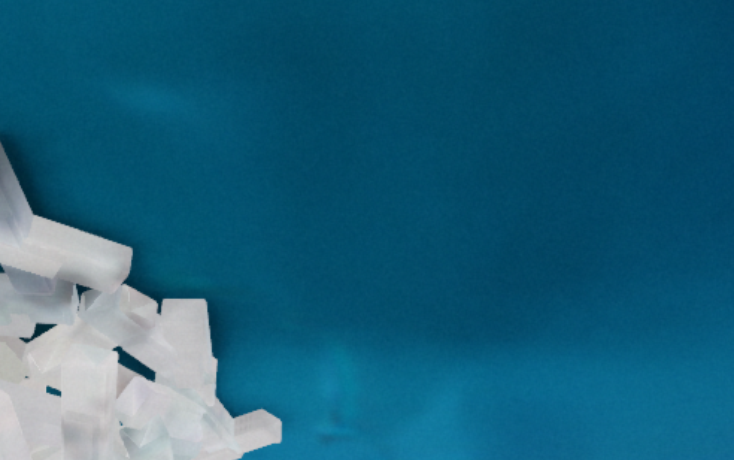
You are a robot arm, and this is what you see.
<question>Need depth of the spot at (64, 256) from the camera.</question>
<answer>It's about 10.7 cm away.</answer>
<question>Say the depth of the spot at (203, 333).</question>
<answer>The depth is 12.5 cm.</answer>
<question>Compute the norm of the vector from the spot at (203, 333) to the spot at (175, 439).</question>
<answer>They're about 4.0 cm apart.</answer>
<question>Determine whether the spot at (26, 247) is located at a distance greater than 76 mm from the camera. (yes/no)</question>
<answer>Yes.</answer>
